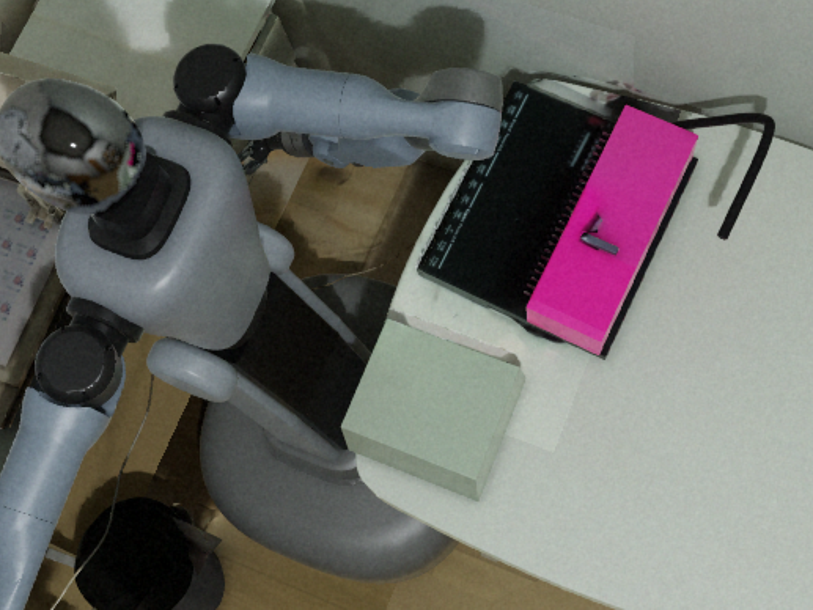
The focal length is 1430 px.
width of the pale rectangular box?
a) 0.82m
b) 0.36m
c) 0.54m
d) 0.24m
d
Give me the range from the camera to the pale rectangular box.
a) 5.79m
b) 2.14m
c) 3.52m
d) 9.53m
b
